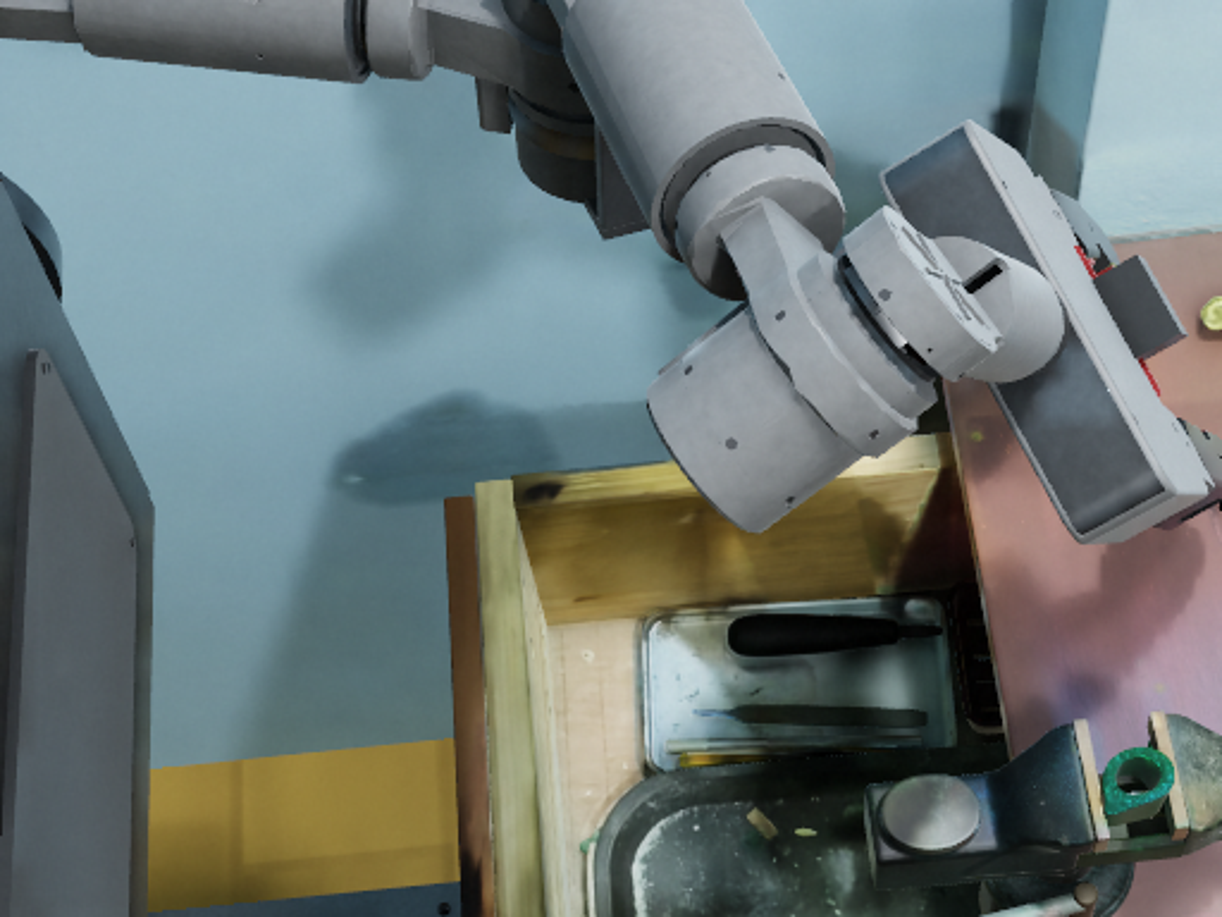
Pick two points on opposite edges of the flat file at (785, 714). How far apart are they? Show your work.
Actual size ≈ 14.2 cm
Opposite edges: (692, 711), (928, 719)
Size in the image = √((928 - 692)² + (719 - 711)²) = 236 px
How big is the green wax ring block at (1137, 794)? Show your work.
Actual size ≈ 3.4 cm
Opposite edges: (1137, 748), (1137, 820)
Size in the image = 820 - 748 = 72 px
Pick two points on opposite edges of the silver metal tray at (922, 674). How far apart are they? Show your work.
Actual size ≈ 18.8 cm
Opposite edges: (642, 693), (949, 665)
Size in the image = √((949 - 642)² + (693 - 665)²) = 308 px
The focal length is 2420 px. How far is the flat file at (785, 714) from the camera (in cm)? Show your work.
Depth = focal length · actual size / size in the image = 2420 · 14.2 / 236 = 145.6 cm
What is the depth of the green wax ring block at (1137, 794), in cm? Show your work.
Depth = focal length · actual size / size in the image = 2420 · 3.4 / 72 = 114.3 cm
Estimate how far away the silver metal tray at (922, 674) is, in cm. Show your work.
Depth = focal length · actual size / size in the image = 2420 · 18.8 / 308 = 147.7 cm
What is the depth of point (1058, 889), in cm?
118.5
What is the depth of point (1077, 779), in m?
1.120
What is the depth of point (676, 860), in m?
1.424
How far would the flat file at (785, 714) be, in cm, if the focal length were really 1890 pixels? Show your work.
Depth = focal length · actual size / size in the image = 1890 · 14.2 / 236 = 113.7 cm
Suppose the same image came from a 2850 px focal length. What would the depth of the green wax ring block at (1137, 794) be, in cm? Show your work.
Depth = focal length · actual size / size in the image = 2850 · 3.4 / 72 = 134.6 cm
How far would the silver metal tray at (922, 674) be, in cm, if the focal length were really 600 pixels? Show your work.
Depth = focal length · actual size / size in the image = 600 · 18.8 / 308 = 36.6 cm
